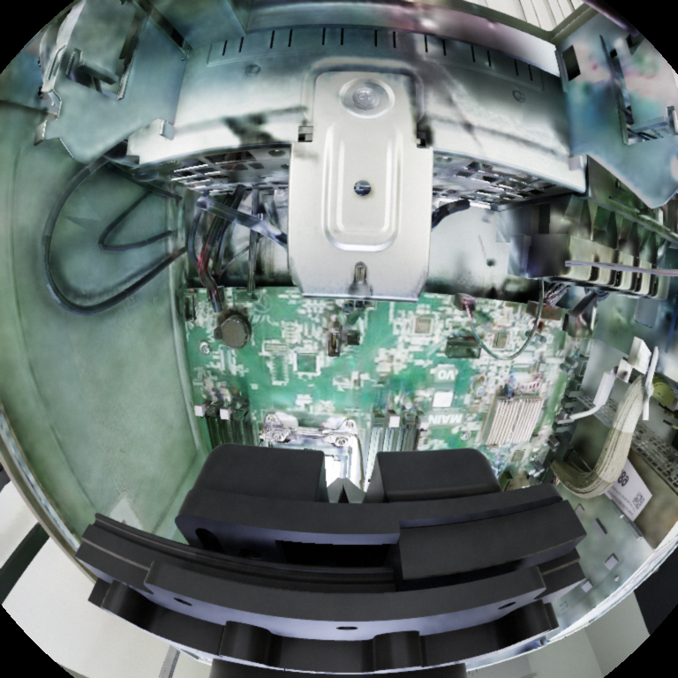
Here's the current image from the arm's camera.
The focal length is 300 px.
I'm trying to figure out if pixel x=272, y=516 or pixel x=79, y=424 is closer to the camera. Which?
Pixel x=272, y=516
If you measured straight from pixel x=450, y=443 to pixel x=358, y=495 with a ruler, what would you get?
145 millimetres
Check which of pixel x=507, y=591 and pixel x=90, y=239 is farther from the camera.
Pixel x=90, y=239
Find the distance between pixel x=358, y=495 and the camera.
96 millimetres
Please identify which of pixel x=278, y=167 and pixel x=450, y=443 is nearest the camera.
Pixel x=278, y=167
